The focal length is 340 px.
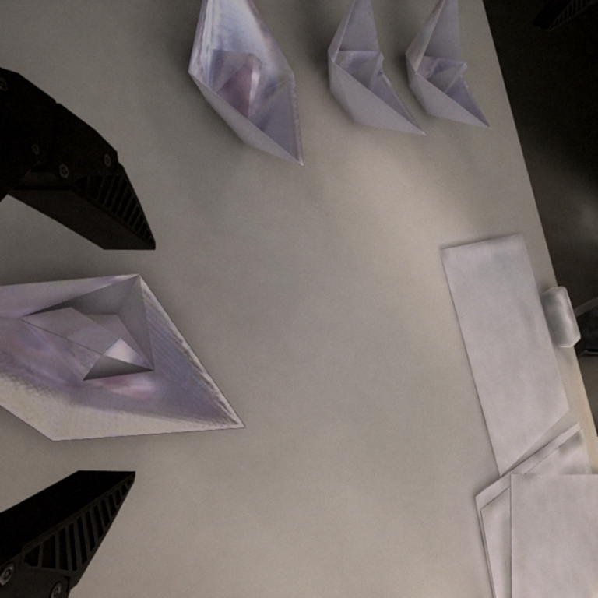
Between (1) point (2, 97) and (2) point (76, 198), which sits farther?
(2) point (76, 198)

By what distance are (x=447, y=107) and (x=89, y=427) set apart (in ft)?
1.595

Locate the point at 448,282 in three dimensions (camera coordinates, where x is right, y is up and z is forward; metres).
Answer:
(0.187, 0.021, 0.427)

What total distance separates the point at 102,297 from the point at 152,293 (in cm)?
3.5

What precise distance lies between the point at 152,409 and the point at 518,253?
0.552 m

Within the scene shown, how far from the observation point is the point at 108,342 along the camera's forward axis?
0.184 meters

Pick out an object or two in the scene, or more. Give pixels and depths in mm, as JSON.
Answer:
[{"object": "pale lavender paper boat", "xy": [84, 368], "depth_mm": 203}, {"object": "single white paper sheet", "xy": [490, 297], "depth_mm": 470}, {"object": "small white block", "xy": [558, 302], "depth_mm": 531}]

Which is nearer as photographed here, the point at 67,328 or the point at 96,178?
the point at 96,178

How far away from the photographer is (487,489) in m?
0.411

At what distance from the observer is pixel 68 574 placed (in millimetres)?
115

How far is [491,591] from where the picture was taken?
15.47 inches

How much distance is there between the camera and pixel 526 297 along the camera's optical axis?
1.712 ft

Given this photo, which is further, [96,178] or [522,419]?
[522,419]

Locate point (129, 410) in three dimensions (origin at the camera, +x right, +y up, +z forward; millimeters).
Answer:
(-100, -66, 201)

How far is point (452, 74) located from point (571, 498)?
0.619 meters

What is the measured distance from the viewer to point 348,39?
1.183ft

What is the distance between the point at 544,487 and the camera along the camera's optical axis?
1.549 feet

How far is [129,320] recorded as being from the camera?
0.230 metres
